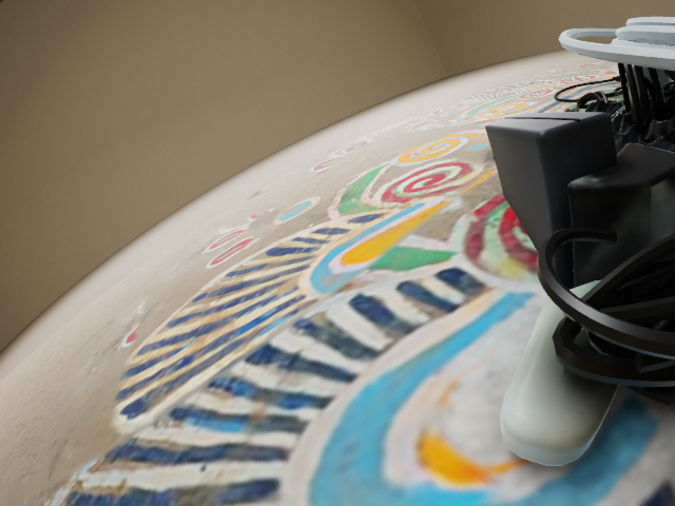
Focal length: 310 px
[request] Give the depth of the white cable coil at (x=629, y=53) relative to the camera. Answer in a sentence.
[reply] The camera's distance to the white cable coil at (x=629, y=53) comes out to 57 millimeters.
[request] What's the camera's distance to the spot at pixel (x=596, y=194)? Answer in a sentence.
[reply] The spot at pixel (x=596, y=194) has a depth from the camera of 63 millimeters.
[request] How far back from the lens is the spot at pixel (x=537, y=185)? Answer in a sentence.
[reply] The estimated depth of the spot at pixel (x=537, y=185) from the camera is 84 millimeters.
[request] how far between the spot at pixel (x=592, y=254) and the white cable coil at (x=629, y=53)
Answer in a sentence.
[reply] From the spot at pixel (x=592, y=254) to the white cable coil at (x=629, y=53) it is 73 millimeters.
[request] Please estimate how far the spot at pixel (x=596, y=194) lies from the spot at pixel (x=537, y=185). Answer in a sentence.
[reply] The actual distance between the spot at pixel (x=596, y=194) and the spot at pixel (x=537, y=185) is close to 22 millimeters.
